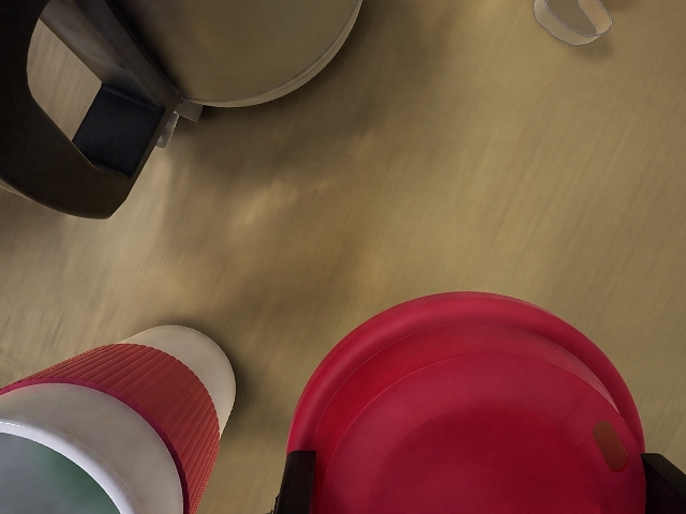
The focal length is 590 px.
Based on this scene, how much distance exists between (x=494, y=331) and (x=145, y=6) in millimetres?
140

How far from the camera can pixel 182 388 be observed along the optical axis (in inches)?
9.13

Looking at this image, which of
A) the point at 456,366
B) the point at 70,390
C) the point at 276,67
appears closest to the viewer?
the point at 456,366

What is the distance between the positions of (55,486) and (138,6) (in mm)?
196

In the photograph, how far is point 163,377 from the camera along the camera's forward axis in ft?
0.74

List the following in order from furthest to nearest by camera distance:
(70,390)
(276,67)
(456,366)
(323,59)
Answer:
(323,59)
(276,67)
(70,390)
(456,366)

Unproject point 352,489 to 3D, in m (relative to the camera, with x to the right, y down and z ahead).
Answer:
(0.002, 0.054, 0.137)

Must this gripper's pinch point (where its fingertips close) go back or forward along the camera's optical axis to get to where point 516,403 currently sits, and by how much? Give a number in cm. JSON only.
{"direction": "back", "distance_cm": 2.5}

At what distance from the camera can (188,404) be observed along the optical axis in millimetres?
226

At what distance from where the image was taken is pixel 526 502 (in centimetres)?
14.4

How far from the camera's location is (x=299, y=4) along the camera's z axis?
0.21m

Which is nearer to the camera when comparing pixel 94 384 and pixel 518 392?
pixel 518 392

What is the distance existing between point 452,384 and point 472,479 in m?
0.03

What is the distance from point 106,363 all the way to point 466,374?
0.463 feet

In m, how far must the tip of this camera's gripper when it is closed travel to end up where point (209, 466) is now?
0.12

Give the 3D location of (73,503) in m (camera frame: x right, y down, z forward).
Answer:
(-0.114, 0.104, 0.250)

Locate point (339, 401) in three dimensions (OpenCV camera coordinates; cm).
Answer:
(-0.1, 3.5, 14.5)

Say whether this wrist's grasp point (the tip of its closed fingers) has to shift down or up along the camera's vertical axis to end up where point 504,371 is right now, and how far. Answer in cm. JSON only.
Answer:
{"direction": "up", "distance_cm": 3.1}

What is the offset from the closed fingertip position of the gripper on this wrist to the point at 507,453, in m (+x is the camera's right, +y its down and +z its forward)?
(0.006, -0.011, -0.019)

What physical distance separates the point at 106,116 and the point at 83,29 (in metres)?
0.07

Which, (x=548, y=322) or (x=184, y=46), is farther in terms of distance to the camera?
(x=184, y=46)

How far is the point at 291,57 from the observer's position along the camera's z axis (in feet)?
0.80

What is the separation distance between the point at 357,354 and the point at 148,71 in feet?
0.46

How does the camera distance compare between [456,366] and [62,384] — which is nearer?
[456,366]

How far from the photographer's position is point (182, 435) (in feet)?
0.68

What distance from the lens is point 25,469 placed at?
23.8 centimetres

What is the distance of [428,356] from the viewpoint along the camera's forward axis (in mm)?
137
